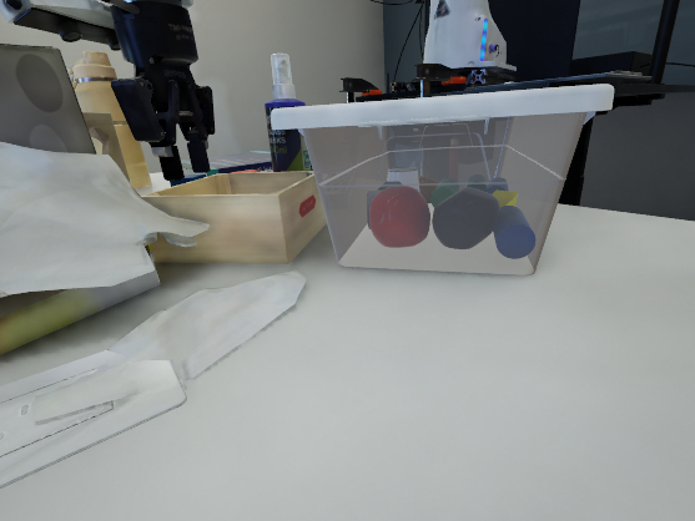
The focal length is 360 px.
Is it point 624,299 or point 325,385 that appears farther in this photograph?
point 624,299

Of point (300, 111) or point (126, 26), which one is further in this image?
point (126, 26)

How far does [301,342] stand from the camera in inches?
7.95

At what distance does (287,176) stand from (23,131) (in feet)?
0.729

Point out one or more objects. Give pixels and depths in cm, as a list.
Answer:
- white crumpled bag [84, 229]: 23.0 cm

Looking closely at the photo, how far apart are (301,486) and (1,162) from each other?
268 mm

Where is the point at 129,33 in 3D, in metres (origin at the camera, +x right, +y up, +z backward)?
(-0.214, 0.223, -0.359)

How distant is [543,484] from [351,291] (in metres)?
0.162

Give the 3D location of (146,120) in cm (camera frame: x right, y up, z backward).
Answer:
(-19.9, 13.9, -36.3)

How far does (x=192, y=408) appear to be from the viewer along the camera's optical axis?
161 mm

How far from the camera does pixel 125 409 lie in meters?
0.162

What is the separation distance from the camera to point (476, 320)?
20.8cm

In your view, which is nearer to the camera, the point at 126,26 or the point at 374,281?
the point at 374,281

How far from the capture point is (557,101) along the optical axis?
0.181m

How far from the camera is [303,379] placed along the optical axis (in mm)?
173

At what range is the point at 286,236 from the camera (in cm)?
30.6

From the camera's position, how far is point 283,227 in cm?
30.1

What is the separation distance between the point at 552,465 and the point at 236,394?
13.0cm
